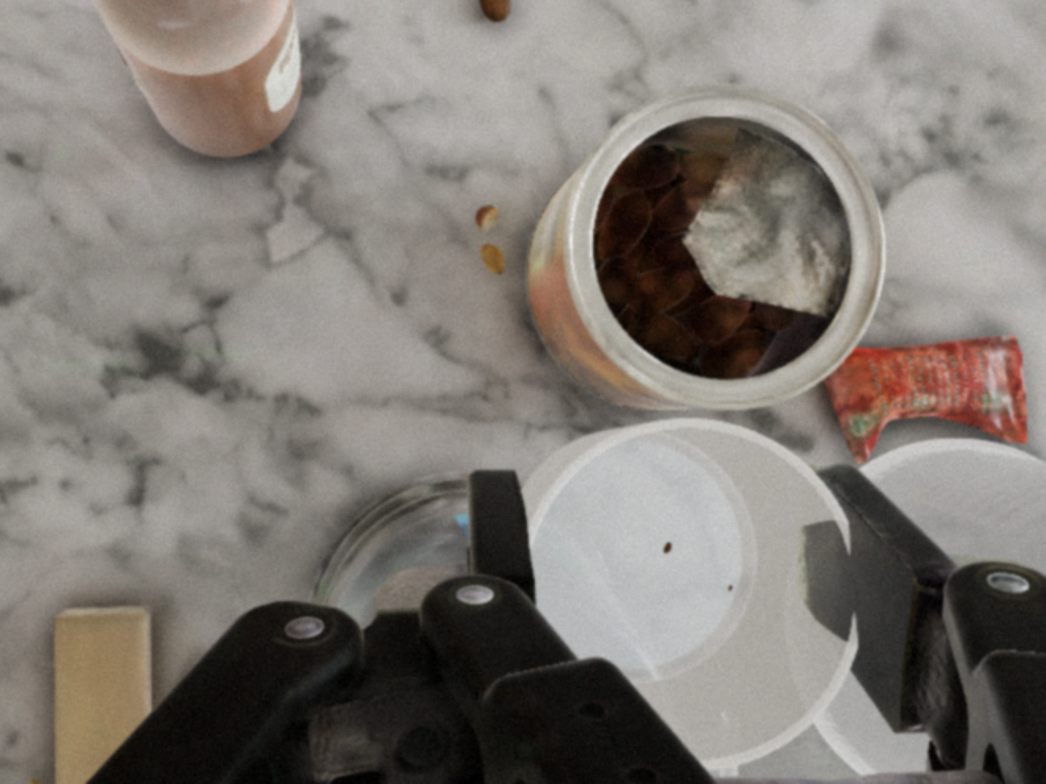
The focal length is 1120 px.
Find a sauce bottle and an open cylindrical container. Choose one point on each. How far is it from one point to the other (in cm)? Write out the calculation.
Sauce bottle: pixel (209, 51), depth ≈ 24.9 cm
Open cylindrical container: pixel (661, 283), depth ≈ 33.2 cm
Gap across the image ≈ 12.5 cm
Depth gap = 33.2 - 24.9 = 8.3 cm
Total distance = sqrt(gap across the image^2 + depth gap^2) = sqrt(12.5^2 + 8.3^2) = 15.0 cm
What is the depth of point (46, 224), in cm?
33.8
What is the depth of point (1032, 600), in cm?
11.8
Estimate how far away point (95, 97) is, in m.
0.341
